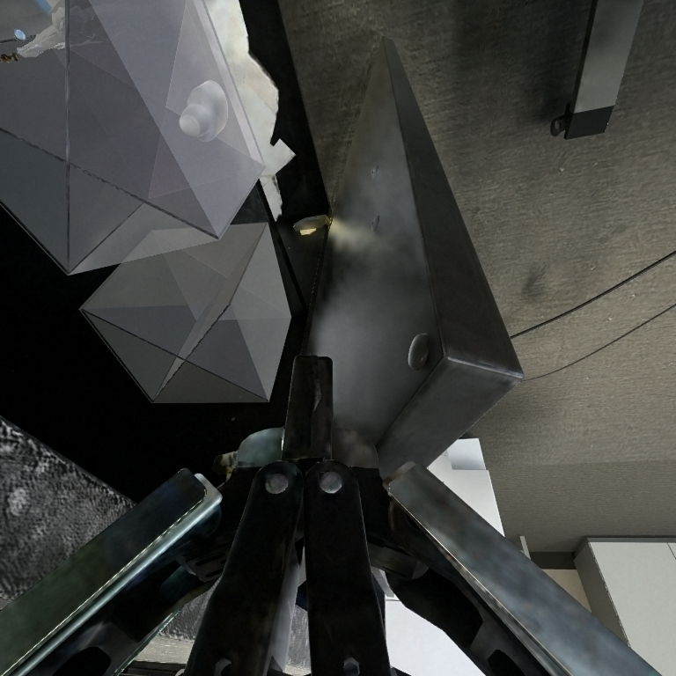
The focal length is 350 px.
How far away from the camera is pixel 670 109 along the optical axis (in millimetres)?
717

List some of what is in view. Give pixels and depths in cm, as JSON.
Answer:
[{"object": "translucent grey box", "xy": [172, 326], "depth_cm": 38.5}]

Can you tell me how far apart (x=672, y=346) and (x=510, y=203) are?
32.79 inches

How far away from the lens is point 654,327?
1119mm

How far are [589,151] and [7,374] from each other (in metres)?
1.223

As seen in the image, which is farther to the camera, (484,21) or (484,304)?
(484,21)

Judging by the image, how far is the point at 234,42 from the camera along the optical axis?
0.547 metres

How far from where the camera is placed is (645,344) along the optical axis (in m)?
1.171

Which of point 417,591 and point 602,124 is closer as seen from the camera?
point 417,591

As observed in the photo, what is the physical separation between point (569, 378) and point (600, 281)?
45.1 cm

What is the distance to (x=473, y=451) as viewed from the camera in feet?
4.979

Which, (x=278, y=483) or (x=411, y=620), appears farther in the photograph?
(x=411, y=620)

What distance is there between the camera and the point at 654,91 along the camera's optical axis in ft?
2.289

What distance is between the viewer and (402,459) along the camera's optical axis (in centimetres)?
10.6

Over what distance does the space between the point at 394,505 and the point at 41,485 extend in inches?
4.12

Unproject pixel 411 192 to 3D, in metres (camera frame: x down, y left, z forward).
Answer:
(-0.056, -0.028, 0.135)

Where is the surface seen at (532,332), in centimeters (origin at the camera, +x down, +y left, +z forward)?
(-1.9, -64.1, 116.1)

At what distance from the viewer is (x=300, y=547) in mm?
87
